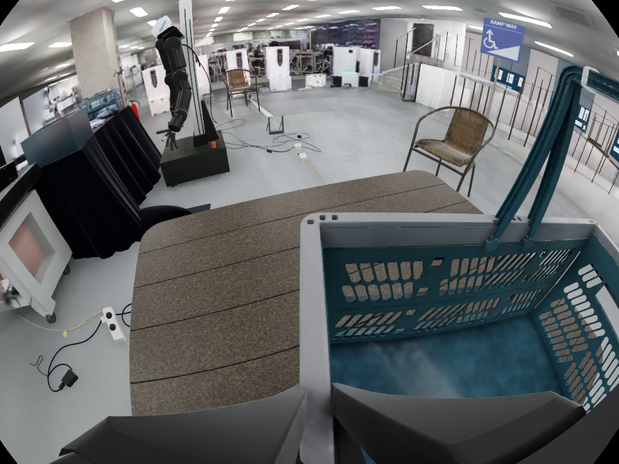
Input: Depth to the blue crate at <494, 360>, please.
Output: Somewhere near 19.2 cm.
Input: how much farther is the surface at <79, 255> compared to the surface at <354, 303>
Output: 105.5 cm behind.
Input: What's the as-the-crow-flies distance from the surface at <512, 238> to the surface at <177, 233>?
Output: My estimate is 51.5 cm.
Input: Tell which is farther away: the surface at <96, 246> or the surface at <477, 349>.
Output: The surface at <96, 246> is further away.
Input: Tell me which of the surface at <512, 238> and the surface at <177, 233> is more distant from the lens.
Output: Farther: the surface at <177, 233>
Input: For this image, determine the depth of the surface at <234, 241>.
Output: I'd say 44.4 cm.
